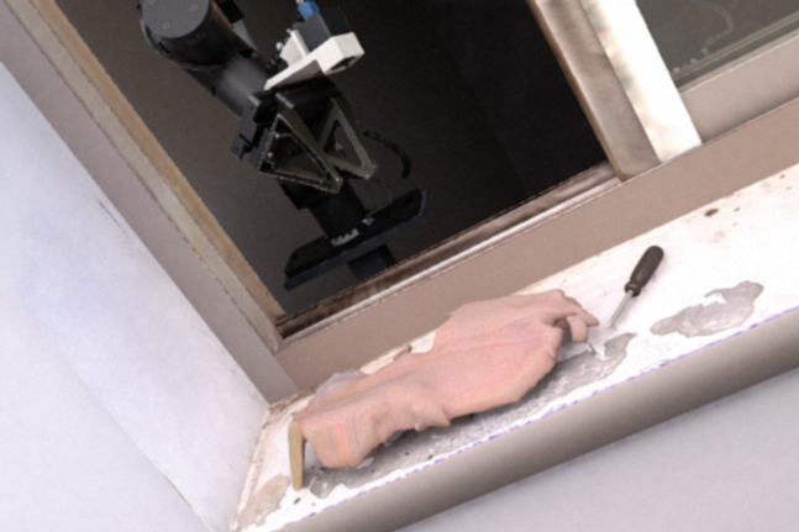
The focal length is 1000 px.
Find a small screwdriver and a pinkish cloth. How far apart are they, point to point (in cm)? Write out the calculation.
Small screwdriver: at (640, 275), depth ≈ 82.0 cm
Pinkish cloth: at (335, 423), depth ≈ 79.1 cm
Difference across the image ≈ 27.4 cm
Depth difference = 82.0 - 79.1 = 2.9 cm
Total distance = √(difference across the image² + depth difference²) = √(27.4² + 2.9²) = 27.6 cm
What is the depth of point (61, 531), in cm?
86.8
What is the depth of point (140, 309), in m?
0.87
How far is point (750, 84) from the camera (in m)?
0.84
